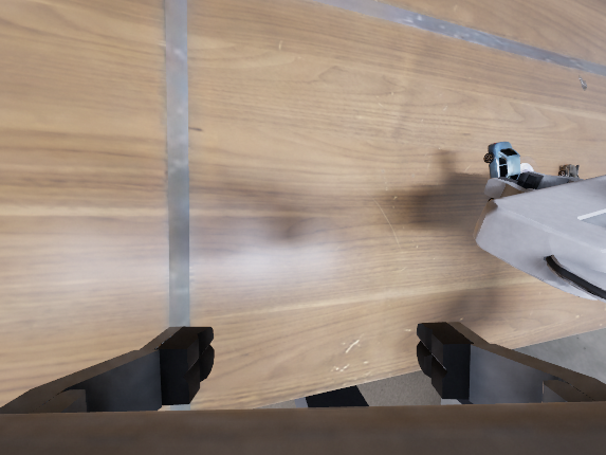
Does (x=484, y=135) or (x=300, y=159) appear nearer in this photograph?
(x=300, y=159)

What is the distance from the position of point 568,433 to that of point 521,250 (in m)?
0.149

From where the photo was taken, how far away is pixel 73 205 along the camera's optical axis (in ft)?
0.690

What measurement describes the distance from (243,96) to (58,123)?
0.158 metres

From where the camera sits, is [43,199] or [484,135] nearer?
[43,199]

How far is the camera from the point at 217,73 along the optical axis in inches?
9.03

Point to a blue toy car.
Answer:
(511, 166)

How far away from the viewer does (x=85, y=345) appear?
0.216 metres

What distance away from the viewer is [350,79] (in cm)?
25.9

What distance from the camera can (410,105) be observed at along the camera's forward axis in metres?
0.277

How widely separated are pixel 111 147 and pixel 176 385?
0.754ft

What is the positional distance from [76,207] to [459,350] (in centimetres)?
29.1

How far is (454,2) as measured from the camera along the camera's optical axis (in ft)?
0.935

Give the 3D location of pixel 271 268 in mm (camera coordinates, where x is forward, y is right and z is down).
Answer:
(248, -32, 45)

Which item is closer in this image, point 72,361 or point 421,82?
point 72,361

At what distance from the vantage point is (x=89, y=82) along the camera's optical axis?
20.9cm

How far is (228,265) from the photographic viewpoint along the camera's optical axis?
0.784ft

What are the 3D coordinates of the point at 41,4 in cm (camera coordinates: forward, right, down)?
(20.0, -21.3, -18.4)
